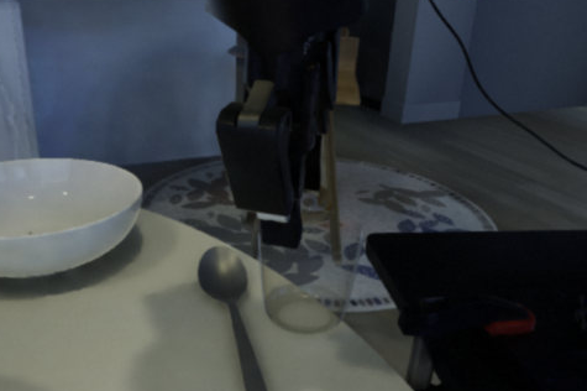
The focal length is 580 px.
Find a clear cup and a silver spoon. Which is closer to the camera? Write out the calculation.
Clear cup: pixel (316, 281), depth ≈ 37.9 cm
Silver spoon: pixel (226, 267), depth ≈ 47.0 cm
Compare the depths: 37.9 < 47.0
Answer: clear cup
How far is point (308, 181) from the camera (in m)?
0.362
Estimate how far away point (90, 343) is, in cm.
38.6
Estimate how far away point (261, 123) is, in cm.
23.5
